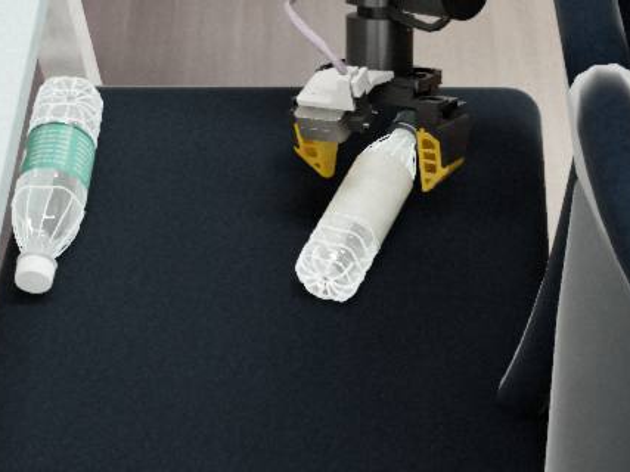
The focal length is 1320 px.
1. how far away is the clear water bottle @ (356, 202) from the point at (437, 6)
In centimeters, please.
18 cm
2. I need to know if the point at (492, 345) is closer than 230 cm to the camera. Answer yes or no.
yes
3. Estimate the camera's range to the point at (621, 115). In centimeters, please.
51 cm
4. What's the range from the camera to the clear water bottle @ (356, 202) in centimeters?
108 cm
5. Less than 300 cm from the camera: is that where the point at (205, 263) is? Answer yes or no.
yes
